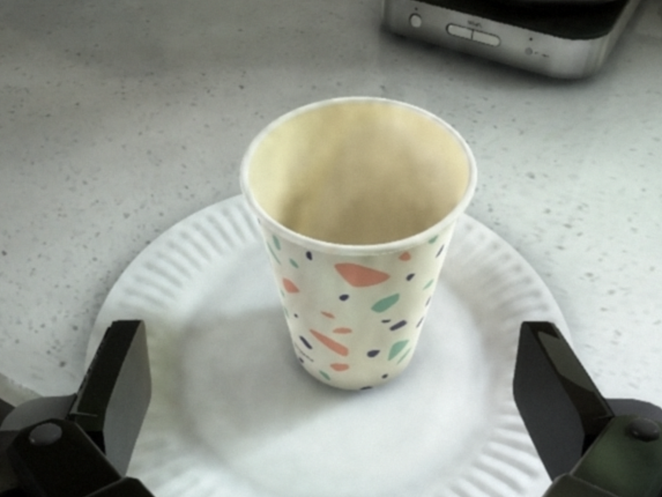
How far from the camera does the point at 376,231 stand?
34.0cm

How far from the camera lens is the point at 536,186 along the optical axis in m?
0.43

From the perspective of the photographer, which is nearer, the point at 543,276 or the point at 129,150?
the point at 543,276

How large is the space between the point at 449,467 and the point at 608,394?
3.41 inches

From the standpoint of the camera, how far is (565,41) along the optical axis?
1.567 ft

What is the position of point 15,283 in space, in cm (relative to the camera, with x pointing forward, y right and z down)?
(37.7, -17.1, 1.9)

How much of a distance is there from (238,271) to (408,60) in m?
0.24

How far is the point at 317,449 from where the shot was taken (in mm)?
308

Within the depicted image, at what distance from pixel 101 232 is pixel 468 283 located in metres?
0.21

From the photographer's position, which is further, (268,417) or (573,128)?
(573,128)

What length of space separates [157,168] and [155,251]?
9.1 cm

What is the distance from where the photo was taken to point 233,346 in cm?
34.5

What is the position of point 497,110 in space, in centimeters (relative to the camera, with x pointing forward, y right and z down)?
(48.2, 11.3, -9.4)

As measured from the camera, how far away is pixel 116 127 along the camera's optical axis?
0.47m

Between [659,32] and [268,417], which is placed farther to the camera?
[659,32]

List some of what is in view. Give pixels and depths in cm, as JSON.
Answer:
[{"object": "speckled paper cup", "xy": [337, 217], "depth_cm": 33.5}]

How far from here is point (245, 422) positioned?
1.037 ft

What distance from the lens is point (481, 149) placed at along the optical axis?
0.45m
